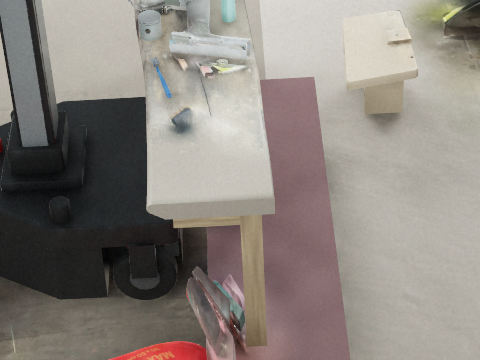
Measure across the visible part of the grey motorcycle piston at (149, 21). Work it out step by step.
Physical size ≈ 7.9 cm
Edges: (148, 10), (151, 40)
Apparent size = sqrt((151 - 148)^2 + (40 - 10)^2) = 30 px
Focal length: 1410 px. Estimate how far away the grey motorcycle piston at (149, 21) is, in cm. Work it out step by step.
Distance = focal length * physical size / apparent size = 1410 * 7.9 / 30 = 371.3 cm
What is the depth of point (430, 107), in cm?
445.8
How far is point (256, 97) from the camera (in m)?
3.40
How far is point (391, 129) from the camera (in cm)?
438.2
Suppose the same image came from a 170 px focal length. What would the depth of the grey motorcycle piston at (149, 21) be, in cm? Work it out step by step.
Distance = focal length * physical size / apparent size = 170 * 7.9 / 30 = 44.8 cm
